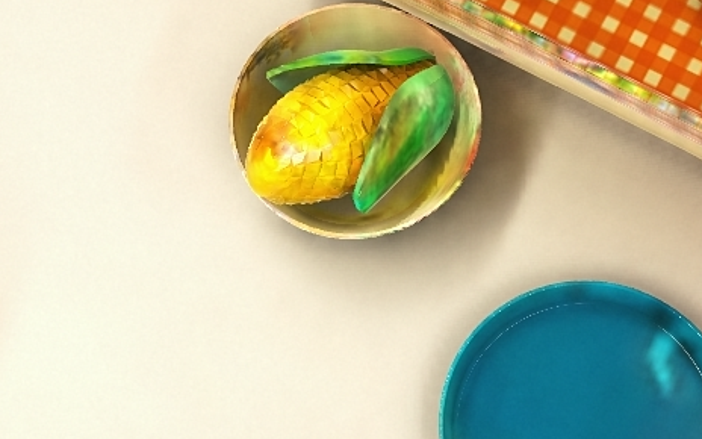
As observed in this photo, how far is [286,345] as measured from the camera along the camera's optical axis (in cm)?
94.1

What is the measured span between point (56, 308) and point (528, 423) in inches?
6.40

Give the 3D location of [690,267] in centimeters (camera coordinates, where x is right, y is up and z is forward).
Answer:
(11.5, -1.6, 95.1)

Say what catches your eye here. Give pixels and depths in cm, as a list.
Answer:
- yellow toy food (330, 106): 91.1 cm
- teal plate (530, 415): 93.3 cm

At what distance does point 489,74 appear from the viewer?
0.970m

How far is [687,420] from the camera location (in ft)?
3.060

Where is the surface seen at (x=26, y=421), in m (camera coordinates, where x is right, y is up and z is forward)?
(-0.108, -0.067, 0.932)

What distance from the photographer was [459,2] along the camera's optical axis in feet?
2.853

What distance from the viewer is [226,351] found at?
3.084 ft

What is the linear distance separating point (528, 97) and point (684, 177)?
60 millimetres

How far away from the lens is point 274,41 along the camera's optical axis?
93.5 cm

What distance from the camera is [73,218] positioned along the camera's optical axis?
3.127 feet

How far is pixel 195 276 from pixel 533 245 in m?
0.115

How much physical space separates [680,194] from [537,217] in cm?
4.9

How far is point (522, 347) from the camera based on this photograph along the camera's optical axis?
36.98 inches

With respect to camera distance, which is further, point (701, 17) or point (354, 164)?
point (701, 17)
